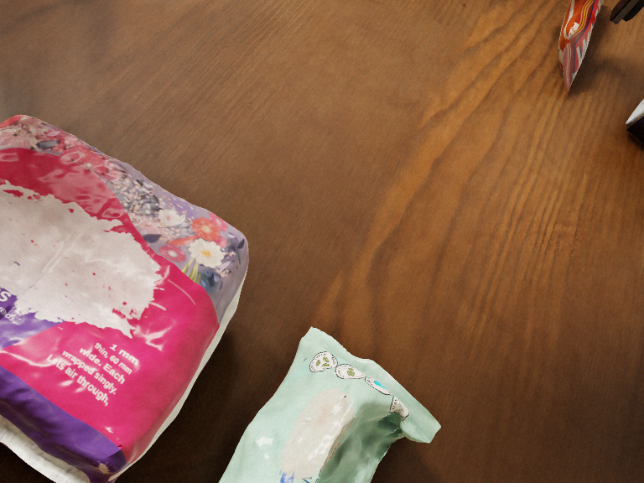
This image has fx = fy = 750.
**Question:** Can you tell if the spot at pixel column 205, row 266 is closer to the camera than the chocolate wafer bar at column 574, row 23? Answer yes or no.
**Answer:** Yes

**Question:** camera to the spot at pixel column 424, row 21 distance pls
Report lengths in mm. Digits only.
**Answer:** 581

**Question:** Depth reading at the spot at pixel column 466, row 59? Report lengths in mm. Digits only.
**Answer:** 575

**Question:** Along the viewing direction, how far away is the spot at pixel column 440, row 209? Report lengths in mm. Digits only.
**Answer:** 477

**Question:** The spot at pixel column 92, row 303: less than 400 mm from camera? Answer yes or no.
**Answer:** Yes

**Question:** i need the depth for the spot at pixel column 87, row 261
Report lengths in mm. Digits only.
**Answer:** 303

**Question:** At what distance from the camera does the spot at pixel column 64, row 402 appear? Report lengths in mm. Digits only.
**Answer:** 264

